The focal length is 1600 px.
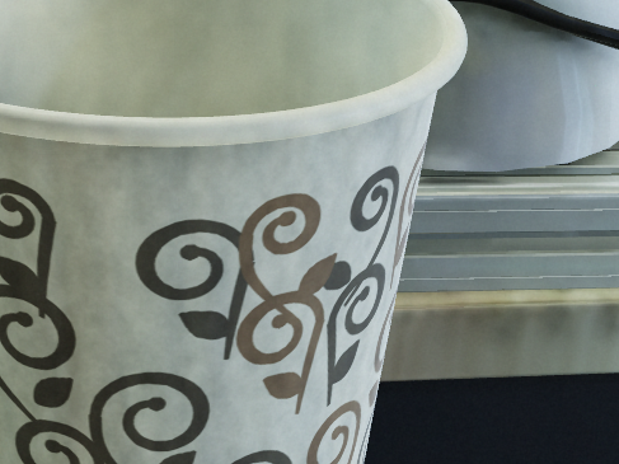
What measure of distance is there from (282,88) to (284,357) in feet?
0.22

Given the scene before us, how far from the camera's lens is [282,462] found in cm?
22.3

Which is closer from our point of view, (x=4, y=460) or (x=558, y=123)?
(x=4, y=460)

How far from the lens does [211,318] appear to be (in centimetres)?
20.3

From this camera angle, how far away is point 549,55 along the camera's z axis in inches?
21.26

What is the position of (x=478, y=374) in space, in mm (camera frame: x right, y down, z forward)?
(59, 49, 553)

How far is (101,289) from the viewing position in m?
0.20

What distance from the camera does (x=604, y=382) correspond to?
0.57m

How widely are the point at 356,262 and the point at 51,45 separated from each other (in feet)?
0.26

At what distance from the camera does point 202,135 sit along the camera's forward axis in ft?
0.61

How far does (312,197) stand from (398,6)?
0.05 metres

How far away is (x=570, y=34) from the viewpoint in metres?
0.54

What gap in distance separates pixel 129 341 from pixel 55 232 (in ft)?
0.06

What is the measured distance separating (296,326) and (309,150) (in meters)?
0.03

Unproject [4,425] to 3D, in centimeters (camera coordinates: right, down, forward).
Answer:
(-4.1, 2.6, 21.6)

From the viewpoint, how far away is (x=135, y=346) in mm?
204

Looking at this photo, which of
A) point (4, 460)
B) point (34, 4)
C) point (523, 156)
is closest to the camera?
point (4, 460)

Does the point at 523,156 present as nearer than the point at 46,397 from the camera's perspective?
No

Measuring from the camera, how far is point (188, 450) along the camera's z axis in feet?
0.70

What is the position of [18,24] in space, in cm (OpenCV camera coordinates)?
(-4.7, -3.3, 25.9)

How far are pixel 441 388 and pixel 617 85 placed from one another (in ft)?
0.41

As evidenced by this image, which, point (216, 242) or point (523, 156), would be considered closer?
point (216, 242)

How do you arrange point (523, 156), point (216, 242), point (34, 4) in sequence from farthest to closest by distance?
point (523, 156)
point (34, 4)
point (216, 242)
